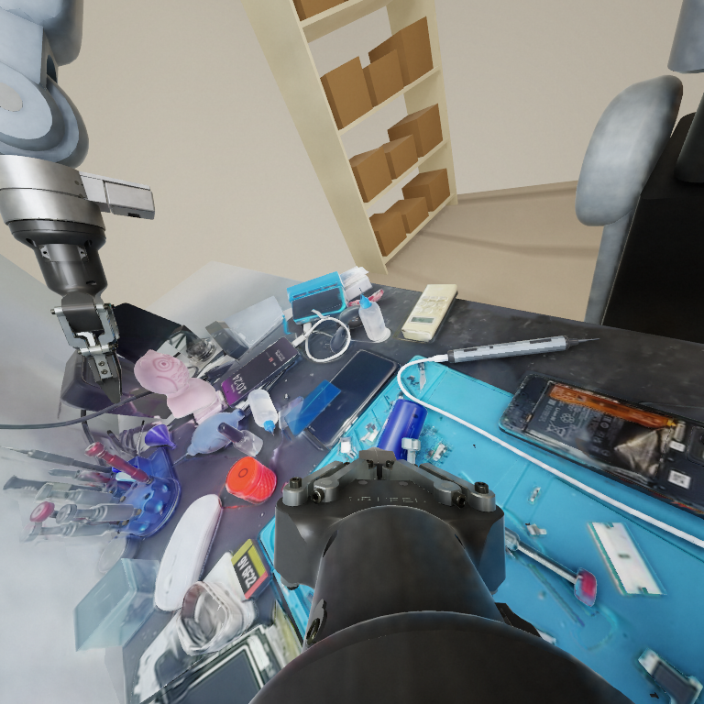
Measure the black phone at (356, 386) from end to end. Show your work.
Actual size ~ 14.8 cm
Endpoints: (314, 436), (382, 357)
Size in pixels = sqrt((382 - 314)**2 + (436 - 357)**2) = 104 px
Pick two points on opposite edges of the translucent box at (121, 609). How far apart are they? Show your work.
Actual size ~ 6.6 cm
Endpoints: (93, 587), (140, 624)
Size in pixels = sqrt((140 - 93)**2 + (624 - 587)**2) = 60 px
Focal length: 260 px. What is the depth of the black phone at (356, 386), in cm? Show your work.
Distance from the camera = focal length * actual size / size in pixels = 260 * 14.8 / 104 = 37.0 cm
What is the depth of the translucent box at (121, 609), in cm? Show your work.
Distance from the camera = focal length * actual size / size in pixels = 260 * 6.6 / 60 = 28.6 cm
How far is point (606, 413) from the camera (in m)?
0.236
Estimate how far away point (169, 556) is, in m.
0.302
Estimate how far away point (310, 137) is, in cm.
152.4
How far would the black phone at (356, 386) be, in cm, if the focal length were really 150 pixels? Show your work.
Distance from the camera = focal length * actual size / size in pixels = 150 * 14.8 / 104 = 21.3 cm
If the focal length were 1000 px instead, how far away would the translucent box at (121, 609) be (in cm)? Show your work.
Distance from the camera = focal length * actual size / size in pixels = 1000 * 6.6 / 60 = 110.0 cm
